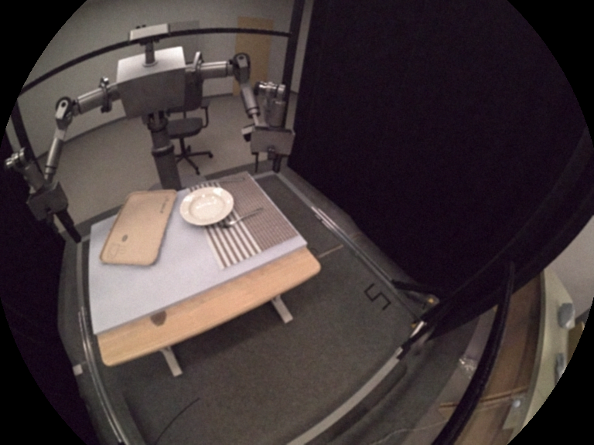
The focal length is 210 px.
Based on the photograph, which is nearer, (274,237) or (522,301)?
(274,237)

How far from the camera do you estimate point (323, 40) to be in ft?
3.693

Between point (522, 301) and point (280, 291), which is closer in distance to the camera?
point (280, 291)

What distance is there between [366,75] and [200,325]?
1.538m

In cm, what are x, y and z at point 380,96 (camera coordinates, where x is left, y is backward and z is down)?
(-50.9, -106.2, -77.4)

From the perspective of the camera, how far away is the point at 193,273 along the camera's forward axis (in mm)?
587

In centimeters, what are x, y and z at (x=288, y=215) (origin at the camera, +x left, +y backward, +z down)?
(6.8, -177.1, -6.2)

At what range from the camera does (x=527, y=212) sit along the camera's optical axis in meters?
0.605

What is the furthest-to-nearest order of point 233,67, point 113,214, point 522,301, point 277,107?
point 113,214, point 522,301, point 233,67, point 277,107

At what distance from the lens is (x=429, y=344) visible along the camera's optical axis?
109.8cm

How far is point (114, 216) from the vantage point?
0.669m

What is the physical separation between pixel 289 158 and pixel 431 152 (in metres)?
1.383

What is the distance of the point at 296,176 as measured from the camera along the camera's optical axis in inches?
86.02

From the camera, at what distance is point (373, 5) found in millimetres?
730

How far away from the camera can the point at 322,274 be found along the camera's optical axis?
1.420 meters

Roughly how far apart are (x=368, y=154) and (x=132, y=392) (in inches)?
83.66

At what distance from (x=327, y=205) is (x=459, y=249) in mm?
1204
